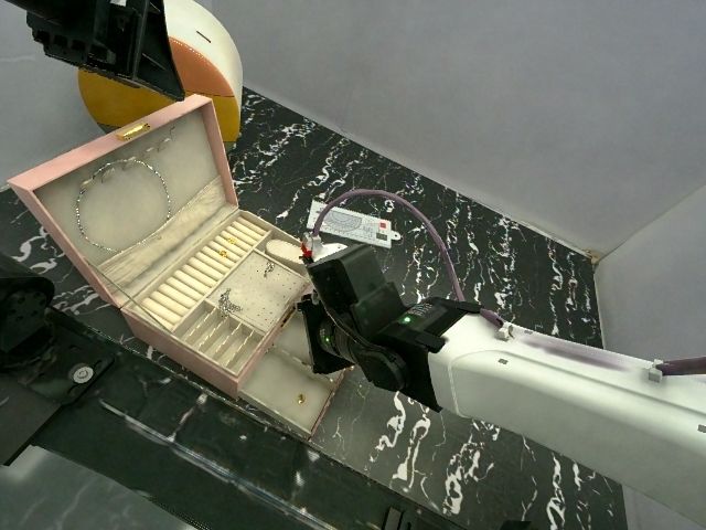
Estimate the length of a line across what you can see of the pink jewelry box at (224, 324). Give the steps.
Real span ≈ 39.0 cm
Edges: (105, 134), (289, 428)
Span in pixels = √((289 - 105)² + (428 - 134)²) = 347 px
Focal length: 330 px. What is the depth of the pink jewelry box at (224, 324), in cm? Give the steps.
Depth = focal length × real span / span in pixels = 330 × 39.0 / 347 = 37.1 cm
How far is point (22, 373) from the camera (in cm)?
38.9
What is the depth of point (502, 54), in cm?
67.9
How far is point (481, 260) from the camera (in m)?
0.758
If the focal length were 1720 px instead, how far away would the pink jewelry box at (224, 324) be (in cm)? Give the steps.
Depth = focal length × real span / span in pixels = 1720 × 39.0 / 347 = 193.3 cm
